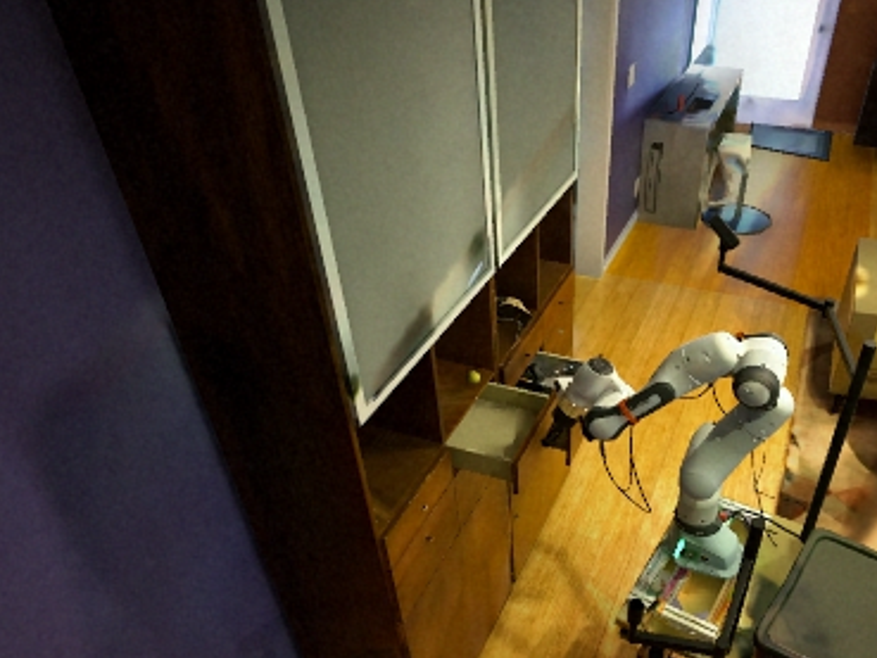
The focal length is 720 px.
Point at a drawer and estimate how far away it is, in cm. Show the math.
Location: (409, 573)
Opposite edges: (392, 602), (456, 495)
Span in pixels = √((456 - 392)² + (602 - 495)²) = 125 px
True span ≈ 35.8 cm
Distance from the camera = focal length · true span / span in pixels = 720 · 35.8 / 125 = 206.2 cm
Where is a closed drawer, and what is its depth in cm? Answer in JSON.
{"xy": [533, 331], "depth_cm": 244.4}
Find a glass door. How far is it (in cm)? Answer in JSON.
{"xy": [376, 143], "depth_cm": 133.8}
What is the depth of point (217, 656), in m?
1.886
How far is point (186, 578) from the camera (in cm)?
171.1
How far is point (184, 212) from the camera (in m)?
1.284
